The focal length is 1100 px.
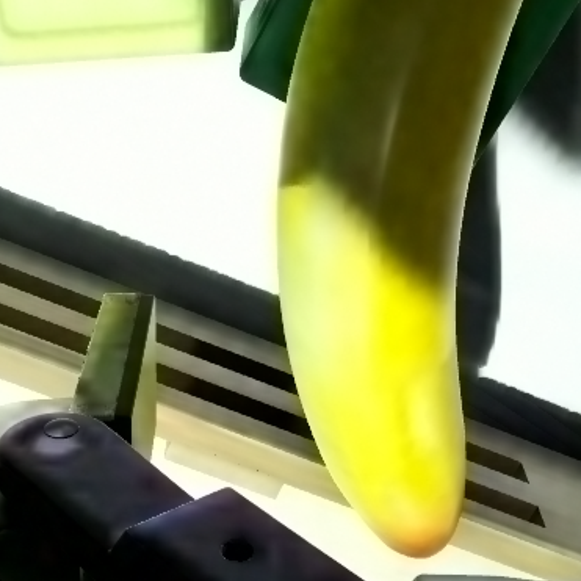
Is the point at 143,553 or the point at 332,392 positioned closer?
the point at 143,553

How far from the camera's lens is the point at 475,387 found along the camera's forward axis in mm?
316

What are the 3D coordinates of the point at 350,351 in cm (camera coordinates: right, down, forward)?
(1.1, 1.2, 21.2)

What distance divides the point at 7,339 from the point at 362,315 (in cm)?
9.1

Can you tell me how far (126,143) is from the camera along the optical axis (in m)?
0.28

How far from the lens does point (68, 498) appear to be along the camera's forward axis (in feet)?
0.33

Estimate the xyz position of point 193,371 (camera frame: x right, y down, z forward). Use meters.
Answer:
(-0.024, 0.020, 0.274)

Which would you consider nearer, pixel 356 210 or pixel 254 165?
pixel 356 210

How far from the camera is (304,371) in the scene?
0.22 metres

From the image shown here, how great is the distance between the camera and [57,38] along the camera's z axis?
0.720 feet

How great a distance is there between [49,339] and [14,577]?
164 millimetres

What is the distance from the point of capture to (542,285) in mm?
303

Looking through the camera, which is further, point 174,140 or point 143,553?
point 174,140

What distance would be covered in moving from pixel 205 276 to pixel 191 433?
0.187 ft

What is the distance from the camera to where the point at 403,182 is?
19.4cm

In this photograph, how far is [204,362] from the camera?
28.1cm

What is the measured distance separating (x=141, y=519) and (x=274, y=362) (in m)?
0.20
